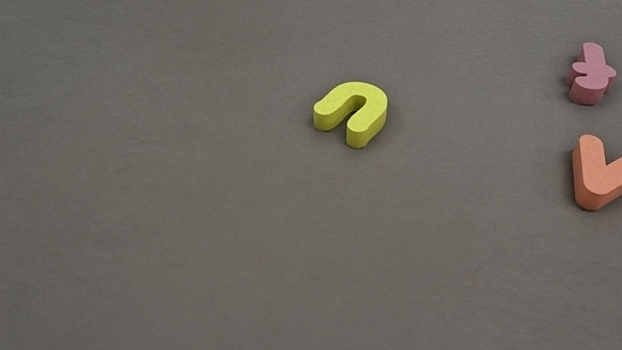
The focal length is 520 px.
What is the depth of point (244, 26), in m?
0.238
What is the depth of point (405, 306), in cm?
13.9
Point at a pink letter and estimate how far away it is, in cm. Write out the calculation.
Pixel: (596, 71)
Edges: (572, 66), (611, 85)
Apparent size = √((611 - 572)² + (85 - 66)²) = 43 px
True size ≈ 1.7 cm
Distance from the camera = focal length × true size / apparent size = 520 × 1.7 / 43 = 20.6 cm
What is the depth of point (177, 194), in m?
0.164
